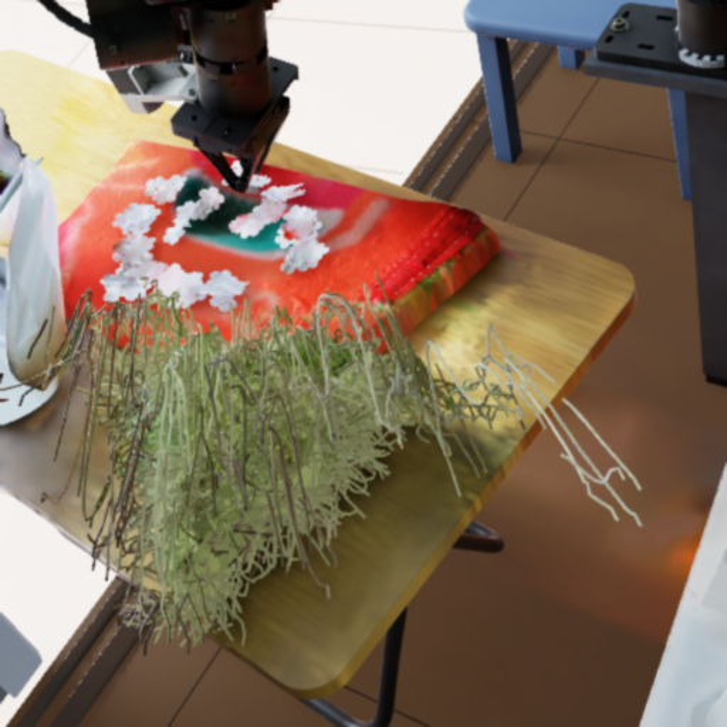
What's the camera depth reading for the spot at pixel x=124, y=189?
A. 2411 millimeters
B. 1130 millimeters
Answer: B.
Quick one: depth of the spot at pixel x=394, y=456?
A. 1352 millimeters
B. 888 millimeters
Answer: B.
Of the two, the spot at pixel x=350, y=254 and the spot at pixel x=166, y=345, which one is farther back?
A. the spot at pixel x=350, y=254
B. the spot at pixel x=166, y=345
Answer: A.
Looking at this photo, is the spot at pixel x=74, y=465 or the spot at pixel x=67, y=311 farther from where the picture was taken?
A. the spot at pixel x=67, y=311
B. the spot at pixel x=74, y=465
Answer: A.
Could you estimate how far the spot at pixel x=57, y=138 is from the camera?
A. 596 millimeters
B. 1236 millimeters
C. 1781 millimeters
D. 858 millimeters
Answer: B.
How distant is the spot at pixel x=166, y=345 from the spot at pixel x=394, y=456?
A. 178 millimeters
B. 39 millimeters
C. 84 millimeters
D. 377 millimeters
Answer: A.
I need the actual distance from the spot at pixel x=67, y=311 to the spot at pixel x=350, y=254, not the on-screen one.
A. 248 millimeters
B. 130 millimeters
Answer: A.
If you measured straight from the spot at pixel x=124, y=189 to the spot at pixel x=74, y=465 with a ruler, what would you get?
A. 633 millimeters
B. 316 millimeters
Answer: B.
